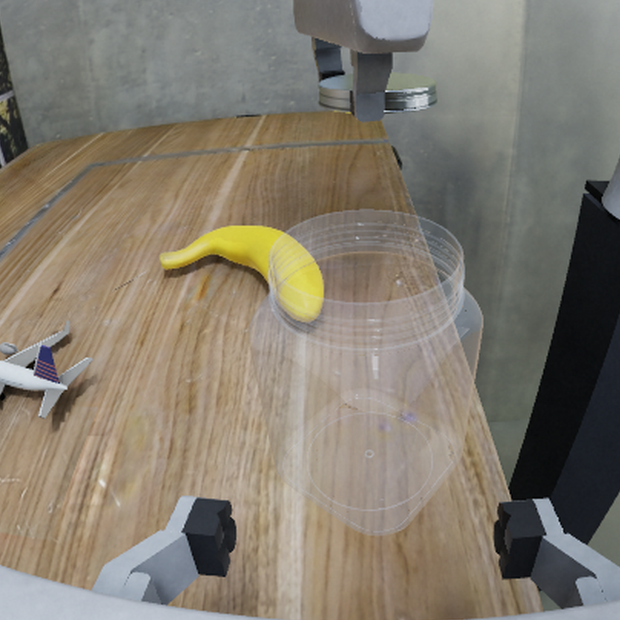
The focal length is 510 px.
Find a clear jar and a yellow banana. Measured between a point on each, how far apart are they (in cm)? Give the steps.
Clear jar: at (378, 376), depth ≈ 17.6 cm
Yellow banana: at (241, 238), depth ≈ 42.1 cm
Difference across the image ≈ 13.8 cm
Depth difference = 42.1 - 17.6 = 24.5 cm
Total distance = √(difference across the image² + depth difference²) = √(13.8² + 24.5²) = 28.1 cm
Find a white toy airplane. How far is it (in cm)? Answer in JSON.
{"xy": [28, 381], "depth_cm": 28.2}
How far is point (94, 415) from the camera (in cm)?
28.9
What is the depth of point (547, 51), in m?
0.883
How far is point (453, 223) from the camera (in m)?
1.077
